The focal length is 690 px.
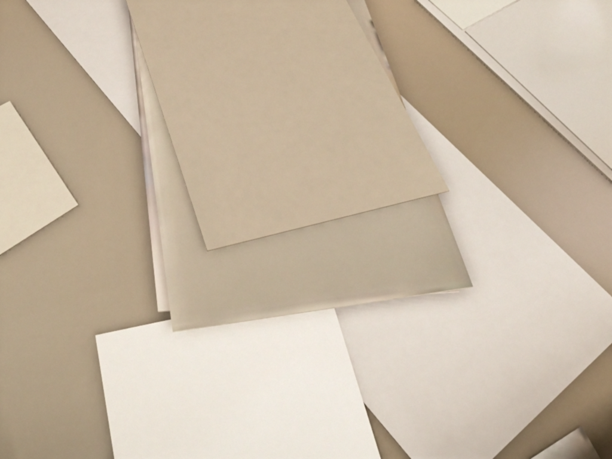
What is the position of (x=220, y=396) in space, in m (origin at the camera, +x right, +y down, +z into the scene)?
(-0.033, 0.064, 0.267)

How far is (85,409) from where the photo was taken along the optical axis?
0.261m

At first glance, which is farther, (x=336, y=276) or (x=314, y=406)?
(x=336, y=276)

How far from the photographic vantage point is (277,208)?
0.308m

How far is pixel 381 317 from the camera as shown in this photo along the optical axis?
0.972 feet

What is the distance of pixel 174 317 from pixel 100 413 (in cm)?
4.5

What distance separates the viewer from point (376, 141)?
0.334m

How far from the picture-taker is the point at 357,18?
0.379 m

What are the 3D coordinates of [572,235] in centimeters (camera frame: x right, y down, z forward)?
(12.9, 0.3, 33.6)

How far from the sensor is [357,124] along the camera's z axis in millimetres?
339

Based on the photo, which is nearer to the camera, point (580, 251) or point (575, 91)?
point (580, 251)

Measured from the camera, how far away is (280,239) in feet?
0.989

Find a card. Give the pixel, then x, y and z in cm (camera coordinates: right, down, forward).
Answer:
[334, 129], at (1.4, -4.8, 33.5)

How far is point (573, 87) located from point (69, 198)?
0.271 meters

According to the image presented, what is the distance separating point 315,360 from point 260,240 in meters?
0.057

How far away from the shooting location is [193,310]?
0.280 meters

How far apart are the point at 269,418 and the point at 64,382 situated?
0.261 feet

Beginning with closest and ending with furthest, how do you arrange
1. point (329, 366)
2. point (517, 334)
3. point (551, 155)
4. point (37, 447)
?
1. point (37, 447)
2. point (329, 366)
3. point (517, 334)
4. point (551, 155)
